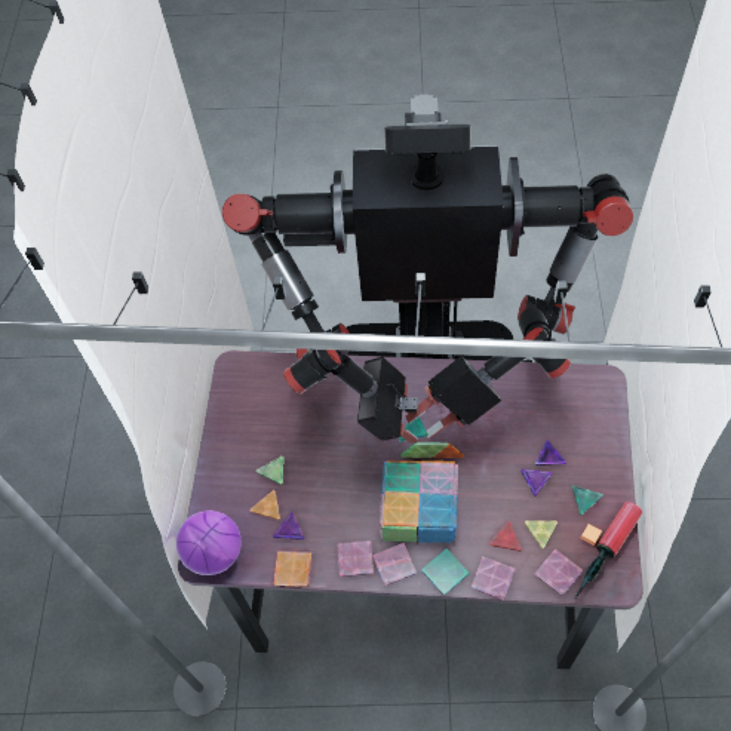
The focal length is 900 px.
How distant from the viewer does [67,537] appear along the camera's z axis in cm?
281.1

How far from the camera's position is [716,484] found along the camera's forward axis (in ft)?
9.116

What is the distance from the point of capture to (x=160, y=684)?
2552mm

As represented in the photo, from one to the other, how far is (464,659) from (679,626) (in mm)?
636

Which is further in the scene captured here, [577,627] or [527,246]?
[527,246]

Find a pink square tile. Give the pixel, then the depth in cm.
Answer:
[487, 573], 190.5 cm

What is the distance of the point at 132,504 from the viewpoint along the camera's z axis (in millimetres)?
2857

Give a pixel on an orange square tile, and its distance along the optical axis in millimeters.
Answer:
(286, 568), 1937 millimeters

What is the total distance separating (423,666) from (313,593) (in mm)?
391

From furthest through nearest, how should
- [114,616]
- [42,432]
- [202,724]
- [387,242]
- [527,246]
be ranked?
1. [527,246]
2. [42,432]
3. [114,616]
4. [202,724]
5. [387,242]

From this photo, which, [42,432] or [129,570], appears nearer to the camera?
[129,570]

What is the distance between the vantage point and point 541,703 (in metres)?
2.458

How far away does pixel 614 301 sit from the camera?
3171 millimetres

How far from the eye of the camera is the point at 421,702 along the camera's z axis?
8.139ft

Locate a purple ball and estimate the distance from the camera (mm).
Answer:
(211,536), 1853 mm

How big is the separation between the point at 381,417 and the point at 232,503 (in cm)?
49.9

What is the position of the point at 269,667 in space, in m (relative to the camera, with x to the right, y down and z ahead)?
(-0.277, 0.870, 2.558)

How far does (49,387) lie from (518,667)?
180.6cm

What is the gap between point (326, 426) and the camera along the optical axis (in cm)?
212.6

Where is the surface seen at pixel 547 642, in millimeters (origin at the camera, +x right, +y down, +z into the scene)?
(528, 802, 2547)
